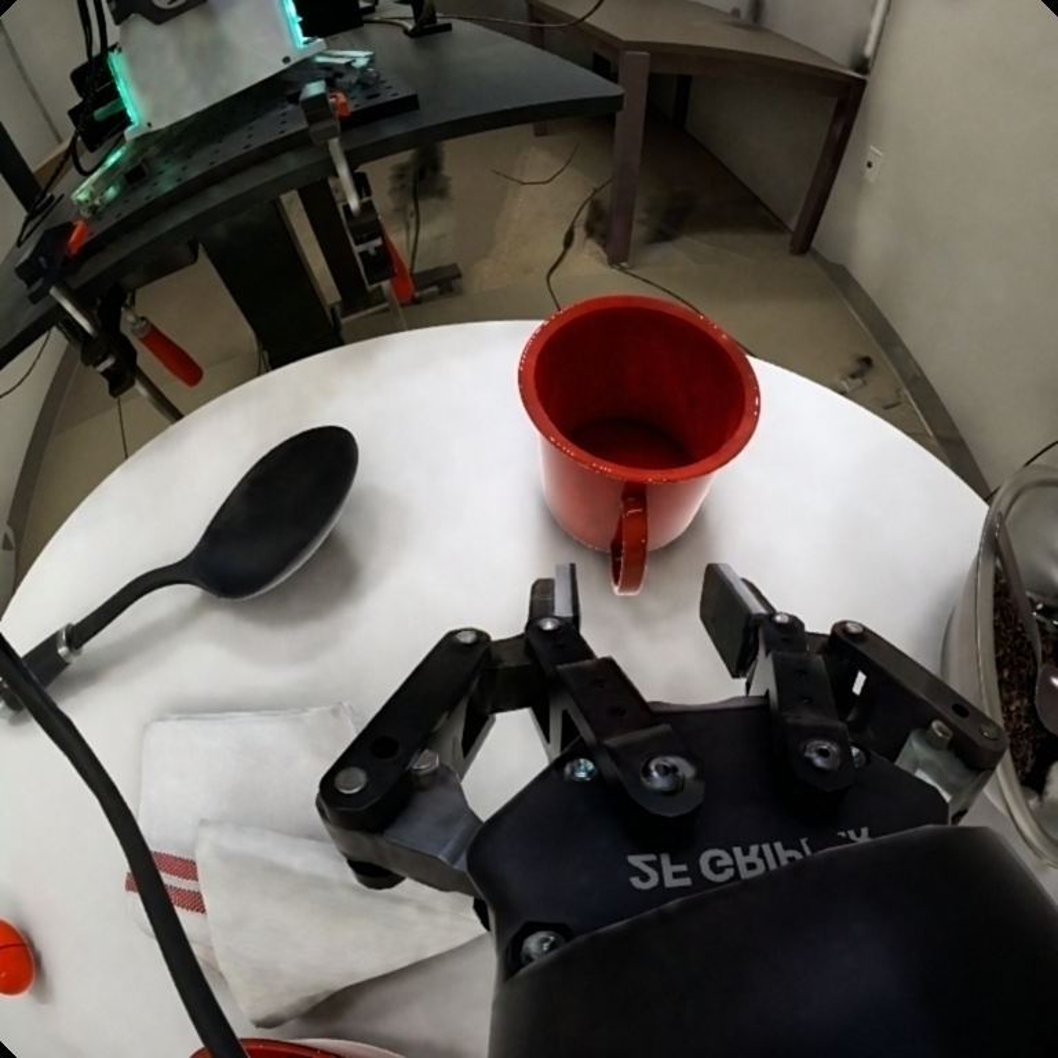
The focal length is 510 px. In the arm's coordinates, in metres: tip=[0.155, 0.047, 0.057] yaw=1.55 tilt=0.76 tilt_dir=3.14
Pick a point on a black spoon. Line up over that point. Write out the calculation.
Black spoon: at (255, 522)
Where the gripper would land: (617, 627)
Gap right in the picture ≈ -0.188 m
Gap up in the picture ≈ 0.050 m
Picture right, in the arm's axes = (cos(yaw), sin(yaw)) = (cos(1.55), sin(1.55)) = (0.021, 1.000)
Picture up, in the arm's axes = (-sin(yaw), cos(yaw)) = (-1.000, 0.021)
Move = gap right × picture right + gap up × picture up = -0.188 × (0.021, 1.000) + 0.050 × (-1.000, 0.021) = (-0.054, -0.187) m
Target = tip + move = (0.155, 0.047) + (-0.054, -0.187) = (0.101, -0.140) m
Distance to move = √((-0.054)² + (-0.187)²) = 0.195 m
Lined up before the move (within 0.02 m)? 0.195 ≥ 0.02, so no
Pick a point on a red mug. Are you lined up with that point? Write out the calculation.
Red mug: at (605, 400)
Where the gripper would land: (617, 627)
Gap right in the picture ≈ -0.002 m
Gap up in the picture ≈ 0.112 m
Picture right, in the arm's axes = (cos(yaw), sin(yaw)) = (cos(1.55), sin(1.55)) = (0.021, 1.000)
Picture up, in the arm's axes = (-sin(yaw), cos(yaw)) = (-1.000, 0.021)
Move = gap right × picture right + gap up × picture up = -0.002 × (0.021, 1.000) + 0.112 × (-1.000, 0.021) = (-0.112, 0.000) m
Target = tip + move = (0.155, 0.047) + (-0.112, 0.000) = (0.043, 0.047) m
Distance to move = √((-0.112)² + 0.000²) = 0.112 m
Lined up (within 0.02 m)? 0.112 ≥ 0.02, so no
